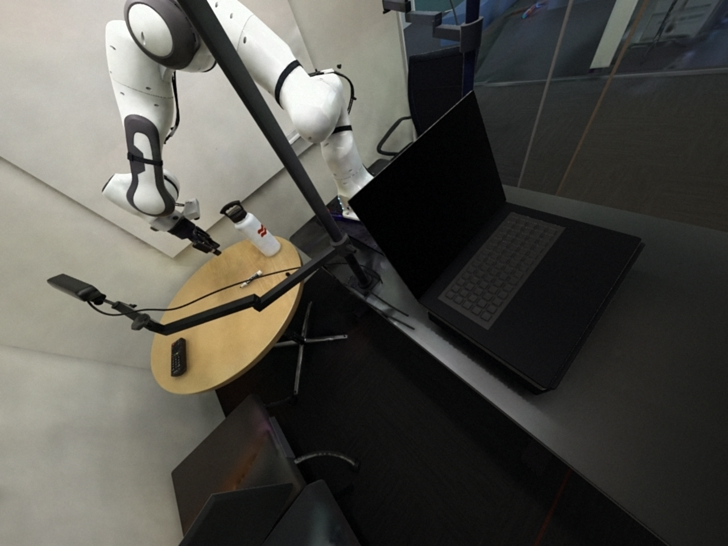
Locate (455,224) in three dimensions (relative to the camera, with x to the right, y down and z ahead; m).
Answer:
(0.202, -0.107, 0.475)

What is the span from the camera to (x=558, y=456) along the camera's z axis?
0.365 m

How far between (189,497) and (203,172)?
4.444 ft

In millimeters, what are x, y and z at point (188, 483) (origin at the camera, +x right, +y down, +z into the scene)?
(-693, 830, 853)

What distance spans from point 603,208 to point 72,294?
1333 mm

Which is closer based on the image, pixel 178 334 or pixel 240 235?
pixel 178 334

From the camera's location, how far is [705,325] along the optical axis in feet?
1.293

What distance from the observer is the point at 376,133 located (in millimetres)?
1679

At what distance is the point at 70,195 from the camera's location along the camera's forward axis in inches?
31.48

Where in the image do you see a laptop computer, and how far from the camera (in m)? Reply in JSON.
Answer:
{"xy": [480, 284], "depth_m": 0.446}

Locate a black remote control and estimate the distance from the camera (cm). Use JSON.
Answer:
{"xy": [178, 345], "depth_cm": 87.1}

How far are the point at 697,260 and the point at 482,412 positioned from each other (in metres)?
0.900

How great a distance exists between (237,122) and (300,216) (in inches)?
24.04

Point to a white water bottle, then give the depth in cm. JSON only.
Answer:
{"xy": [258, 239], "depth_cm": 96.1}

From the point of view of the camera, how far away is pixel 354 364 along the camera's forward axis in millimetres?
1332

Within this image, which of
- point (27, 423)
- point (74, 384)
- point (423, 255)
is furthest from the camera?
point (74, 384)

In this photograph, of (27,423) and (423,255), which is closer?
(423,255)

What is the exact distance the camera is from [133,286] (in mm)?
1057

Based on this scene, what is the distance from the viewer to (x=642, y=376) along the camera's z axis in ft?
1.258

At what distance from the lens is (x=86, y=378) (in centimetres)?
97.7
